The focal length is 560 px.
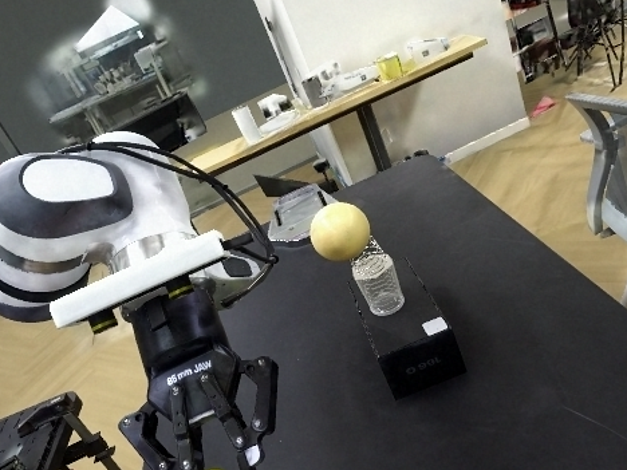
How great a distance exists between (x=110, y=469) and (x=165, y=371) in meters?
0.67

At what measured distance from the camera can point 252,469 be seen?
0.43 m

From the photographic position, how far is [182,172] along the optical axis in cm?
51.1

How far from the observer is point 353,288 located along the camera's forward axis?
0.84 meters

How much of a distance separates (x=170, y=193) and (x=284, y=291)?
57.8 cm

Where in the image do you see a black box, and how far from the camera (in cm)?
[425, 316], 72.2 cm

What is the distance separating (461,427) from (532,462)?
0.294ft

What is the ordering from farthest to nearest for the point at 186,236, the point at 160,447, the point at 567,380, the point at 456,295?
1. the point at 456,295
2. the point at 567,380
3. the point at 186,236
4. the point at 160,447

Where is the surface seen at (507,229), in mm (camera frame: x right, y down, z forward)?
(330, -9, 958)

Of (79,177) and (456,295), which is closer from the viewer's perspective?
(79,177)

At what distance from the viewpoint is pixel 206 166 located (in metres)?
2.22

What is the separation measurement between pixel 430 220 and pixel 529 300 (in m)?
0.33

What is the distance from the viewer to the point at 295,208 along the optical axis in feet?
4.40

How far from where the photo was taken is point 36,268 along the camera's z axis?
46.1 cm

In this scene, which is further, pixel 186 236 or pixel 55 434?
pixel 55 434

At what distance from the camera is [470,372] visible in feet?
2.34

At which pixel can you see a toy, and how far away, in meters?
[378,277], 0.721 meters

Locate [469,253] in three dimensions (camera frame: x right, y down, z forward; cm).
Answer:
(26.2, 3.2, 93.9)

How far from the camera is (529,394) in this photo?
652 mm
